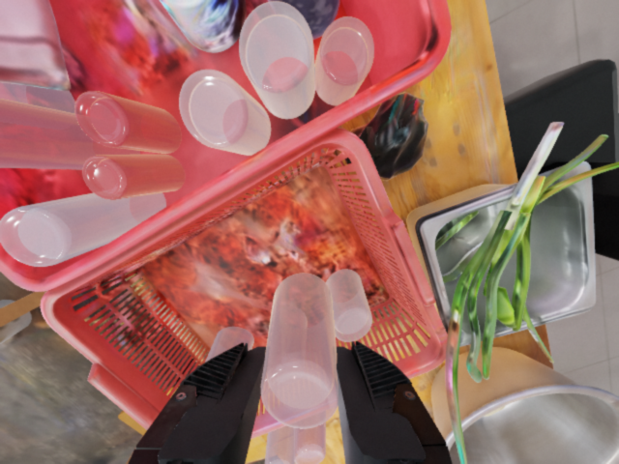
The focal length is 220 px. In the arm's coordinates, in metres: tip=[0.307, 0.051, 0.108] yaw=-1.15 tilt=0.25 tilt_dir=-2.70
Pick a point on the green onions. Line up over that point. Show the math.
Green onions: pixel (482, 263)
Going straight down, the gripper lands at: (304, 256)
Gap right in the picture: about 0.195 m
Gap up in the picture: about 0.034 m (measured in the arm's xy plane; from this camera angle, the point appears below the landing spot)
Picture right, in the arm's axes = (cos(yaw), sin(yaw)) = (cos(-1.15), sin(-1.15)) = (0.408, -0.913)
Picture up, in the arm's axes = (-sin(yaw), cos(yaw)) = (0.913, 0.408)
Move = gap right * picture right + gap up * picture up = 0.195 * (0.408, -0.913) + 0.034 * (0.913, 0.408) = (0.111, -0.164) m
Goal = tip + move = (0.307, 0.051) + (0.111, -0.164) = (0.418, -0.113) m
Distance to move = sqrt(0.111^2 + (-0.164)^2) = 0.198 m
Already lined up (within 0.02 m)? 0.198 >= 0.02, so no
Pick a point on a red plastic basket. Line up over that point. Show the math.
Red plastic basket: pixel (241, 269)
Going straight down, the gripper lands at: (304, 256)
Gap right in the picture: about -0.099 m
Gap up in the picture: about -0.023 m
Picture right, in the arm's axes = (cos(yaw), sin(yaw)) = (cos(-1.15), sin(-1.15)) = (0.408, -0.913)
Picture up, in the arm's axes = (-sin(yaw), cos(yaw)) = (0.913, 0.408)
Move = gap right * picture right + gap up * picture up = -0.099 * (0.408, -0.913) + (-0.023) * (0.913, 0.408) = (-0.061, 0.081) m
Goal = tip + move = (0.307, 0.051) + (-0.061, 0.081) = (0.246, 0.132) m
Distance to move = sqrt((-0.061)^2 + 0.081^2) = 0.101 m
Already lined up (within 0.02 m)? 0.101 >= 0.02, so no
